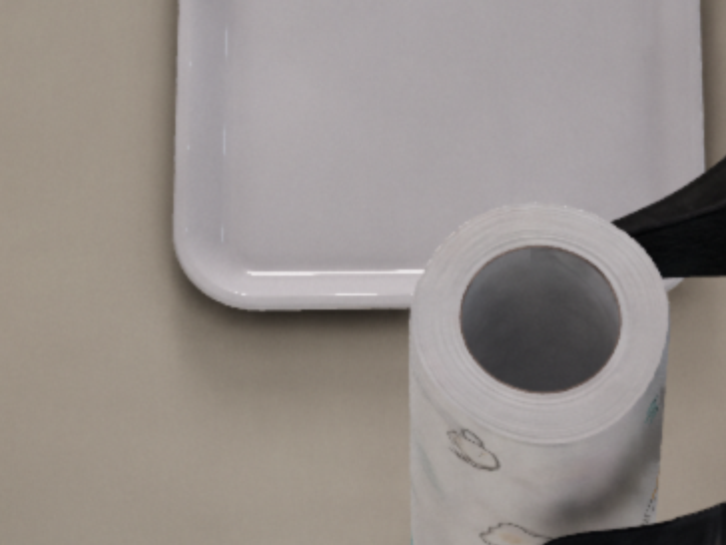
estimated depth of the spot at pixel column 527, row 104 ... 1.85 m.
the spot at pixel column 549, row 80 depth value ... 1.86 m.
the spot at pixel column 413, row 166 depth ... 1.84 m.
